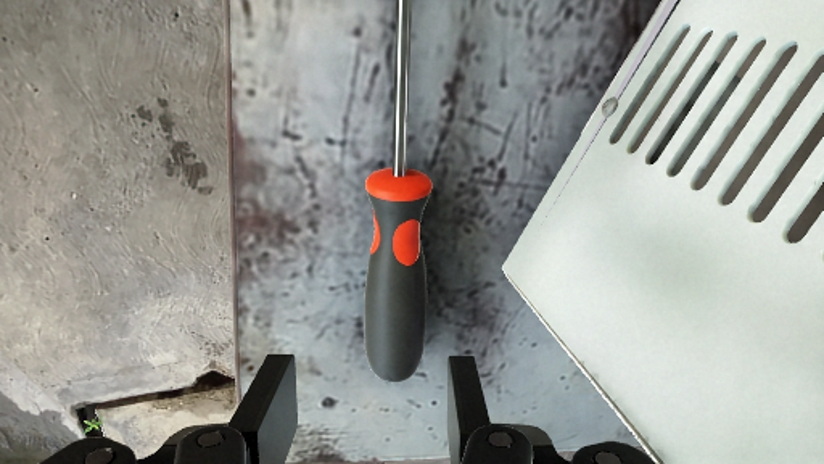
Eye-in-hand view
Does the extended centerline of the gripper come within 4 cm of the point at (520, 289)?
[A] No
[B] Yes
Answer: [A] No
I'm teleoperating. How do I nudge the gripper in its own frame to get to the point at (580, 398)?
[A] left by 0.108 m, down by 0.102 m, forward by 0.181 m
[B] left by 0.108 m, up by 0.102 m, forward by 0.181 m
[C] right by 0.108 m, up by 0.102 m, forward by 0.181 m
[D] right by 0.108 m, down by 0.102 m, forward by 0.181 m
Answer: [D] right by 0.108 m, down by 0.102 m, forward by 0.181 m
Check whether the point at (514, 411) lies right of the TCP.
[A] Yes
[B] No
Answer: [A] Yes
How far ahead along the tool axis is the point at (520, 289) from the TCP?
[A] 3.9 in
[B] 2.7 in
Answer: [A] 3.9 in
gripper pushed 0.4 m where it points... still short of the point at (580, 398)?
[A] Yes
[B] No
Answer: [B] No
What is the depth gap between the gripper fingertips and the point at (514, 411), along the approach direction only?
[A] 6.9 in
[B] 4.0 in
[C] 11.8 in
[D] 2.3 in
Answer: [A] 6.9 in
